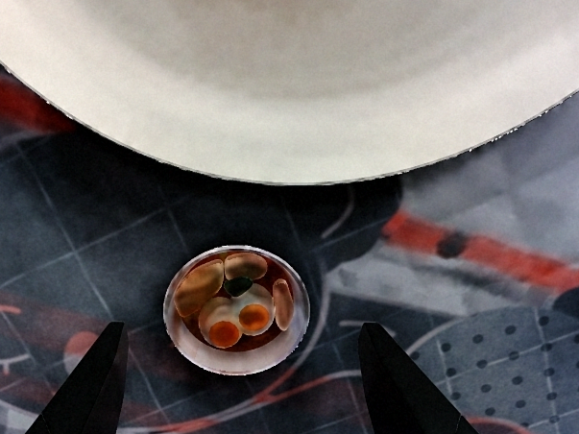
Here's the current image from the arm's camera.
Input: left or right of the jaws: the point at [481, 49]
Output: Right.
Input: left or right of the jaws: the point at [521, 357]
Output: Right.
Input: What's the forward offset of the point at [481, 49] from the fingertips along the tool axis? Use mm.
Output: Around 41 mm.
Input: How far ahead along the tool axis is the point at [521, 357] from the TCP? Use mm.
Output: Around 14 mm.
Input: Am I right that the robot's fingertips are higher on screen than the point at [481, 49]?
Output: No.
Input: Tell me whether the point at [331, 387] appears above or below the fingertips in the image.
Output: Below.
